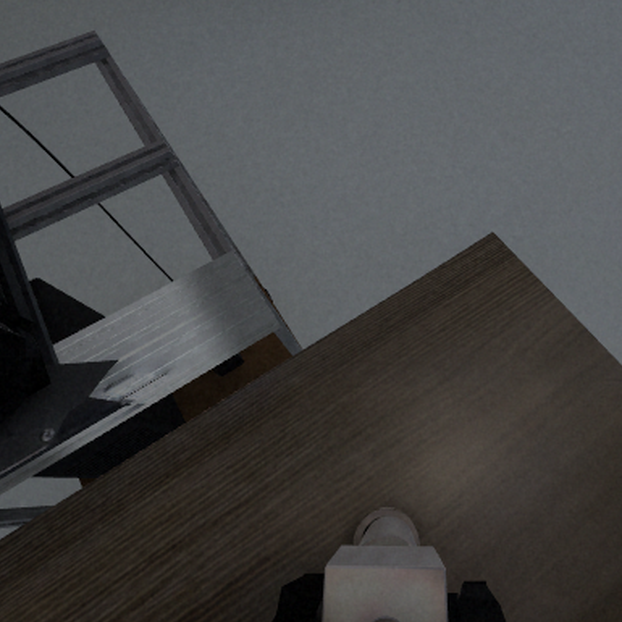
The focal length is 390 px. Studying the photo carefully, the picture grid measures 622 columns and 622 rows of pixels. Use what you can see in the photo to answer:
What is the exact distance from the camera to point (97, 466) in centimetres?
77.7

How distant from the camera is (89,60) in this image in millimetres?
537

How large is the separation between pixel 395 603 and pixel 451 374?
213 mm

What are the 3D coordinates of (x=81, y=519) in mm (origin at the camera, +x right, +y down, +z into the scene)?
(-138, 142, 294)

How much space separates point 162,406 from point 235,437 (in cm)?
58.7

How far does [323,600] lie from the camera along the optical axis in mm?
87

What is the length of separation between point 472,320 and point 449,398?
6.6 centimetres

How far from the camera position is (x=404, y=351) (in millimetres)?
290

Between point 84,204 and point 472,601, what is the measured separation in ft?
1.493

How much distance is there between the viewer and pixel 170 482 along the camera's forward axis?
0.952 feet

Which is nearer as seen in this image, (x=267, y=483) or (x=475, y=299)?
(x=267, y=483)

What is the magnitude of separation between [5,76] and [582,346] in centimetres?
65.4

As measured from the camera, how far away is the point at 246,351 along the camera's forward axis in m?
0.928

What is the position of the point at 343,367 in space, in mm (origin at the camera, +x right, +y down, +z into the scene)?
(34, 47, 296)

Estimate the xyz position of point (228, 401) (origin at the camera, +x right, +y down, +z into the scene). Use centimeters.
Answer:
(-4.9, 7.1, 30.5)

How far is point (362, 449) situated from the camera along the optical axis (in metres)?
0.267

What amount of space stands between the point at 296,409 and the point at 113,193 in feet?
0.958

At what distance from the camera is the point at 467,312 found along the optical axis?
0.291 metres

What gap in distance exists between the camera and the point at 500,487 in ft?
0.770
